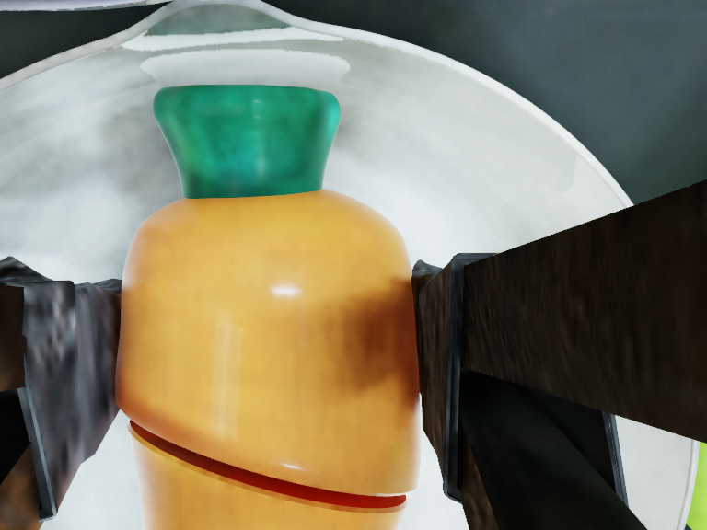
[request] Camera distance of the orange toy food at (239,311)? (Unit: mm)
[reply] 80 mm
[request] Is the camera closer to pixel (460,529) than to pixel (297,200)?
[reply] Nope
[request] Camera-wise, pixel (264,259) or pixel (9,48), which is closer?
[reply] Pixel (264,259)
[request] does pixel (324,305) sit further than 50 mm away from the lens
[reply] Yep
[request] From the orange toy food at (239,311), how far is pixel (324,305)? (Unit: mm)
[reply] 8 mm
